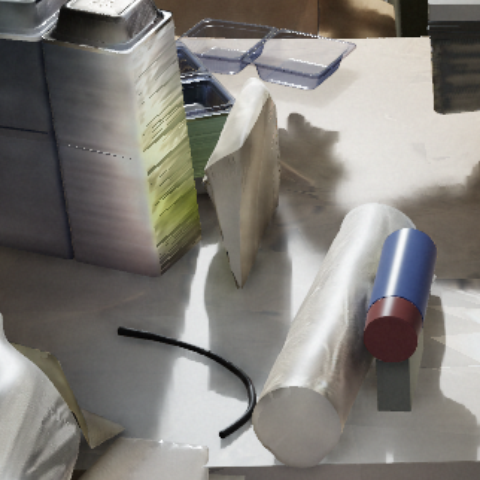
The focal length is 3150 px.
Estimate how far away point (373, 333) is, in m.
2.95
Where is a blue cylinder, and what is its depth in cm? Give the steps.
Pixel: (392, 315)
Edges: (372, 289), (427, 301)
Apparent size = sqrt((427 - 372)^2 + (301 - 289)^2) = 56 px
Actual size: about 5.3 cm
Depth = focal length * actual size / apparent size = 3150 * 5.3 / 56 = 298.1 cm
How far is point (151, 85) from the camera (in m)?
3.21
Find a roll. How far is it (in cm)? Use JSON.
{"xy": [301, 419], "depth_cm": 289.9}
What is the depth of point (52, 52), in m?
3.19
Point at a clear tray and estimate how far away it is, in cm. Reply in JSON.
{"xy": [257, 46], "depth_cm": 371.0}
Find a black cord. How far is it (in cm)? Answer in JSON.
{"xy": [249, 385], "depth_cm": 304.3}
